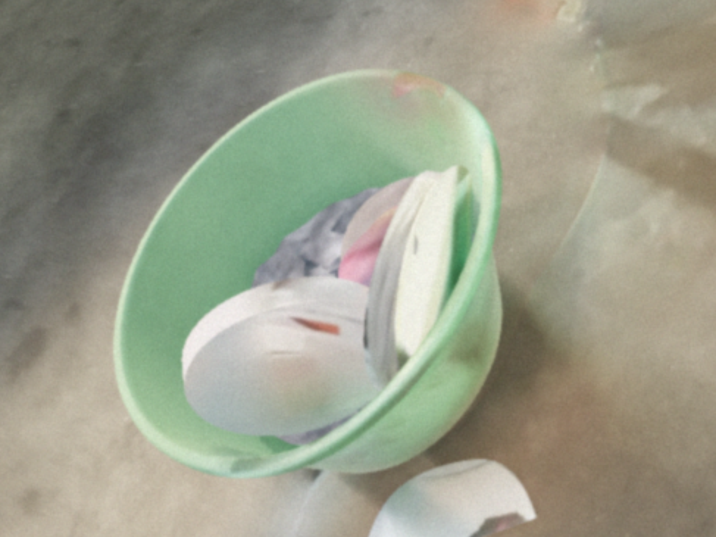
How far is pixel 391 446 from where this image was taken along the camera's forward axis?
2.663 ft

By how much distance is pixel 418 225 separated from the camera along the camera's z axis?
26.28 inches

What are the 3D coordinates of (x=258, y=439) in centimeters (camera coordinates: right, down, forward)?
(-11.0, 18.8, 93.1)

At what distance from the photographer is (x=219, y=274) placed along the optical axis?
3.323 ft

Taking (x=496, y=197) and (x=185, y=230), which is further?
(x=185, y=230)

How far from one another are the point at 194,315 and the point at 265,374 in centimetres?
23.9

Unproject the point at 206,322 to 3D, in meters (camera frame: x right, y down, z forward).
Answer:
(-0.130, 0.047, 0.728)

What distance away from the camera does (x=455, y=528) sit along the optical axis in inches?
33.60

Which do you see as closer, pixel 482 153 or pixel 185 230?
pixel 482 153

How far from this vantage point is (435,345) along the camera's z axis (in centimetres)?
65.5

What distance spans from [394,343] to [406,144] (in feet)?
1.07

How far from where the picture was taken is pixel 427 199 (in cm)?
67.0

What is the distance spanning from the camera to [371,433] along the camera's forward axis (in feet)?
2.41

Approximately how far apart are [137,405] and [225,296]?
0.792 feet

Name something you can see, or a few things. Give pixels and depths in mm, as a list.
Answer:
- white round disc (263, 352): 743 mm
- thin curved disc (380, 286): 661 mm

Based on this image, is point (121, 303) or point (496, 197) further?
point (121, 303)

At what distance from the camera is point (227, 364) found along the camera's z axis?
2.441 feet

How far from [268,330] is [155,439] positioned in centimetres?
15.3
